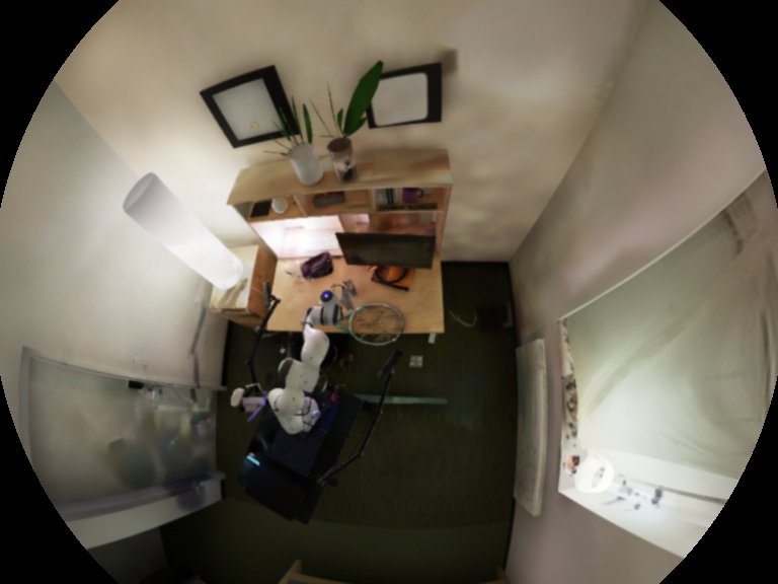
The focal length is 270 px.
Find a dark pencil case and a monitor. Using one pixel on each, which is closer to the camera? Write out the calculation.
Dark pencil case: at (308, 270), depth ≈ 187.7 cm
Monitor: at (399, 250), depth ≈ 153.7 cm
Comparison: 153.7 < 187.7
Closer to the camera: monitor
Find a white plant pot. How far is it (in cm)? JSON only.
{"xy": [305, 164], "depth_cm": 113.4}
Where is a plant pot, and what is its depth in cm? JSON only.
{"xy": [343, 157], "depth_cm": 108.8}
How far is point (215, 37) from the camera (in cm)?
60.8
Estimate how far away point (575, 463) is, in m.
1.19
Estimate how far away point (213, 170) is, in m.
1.39
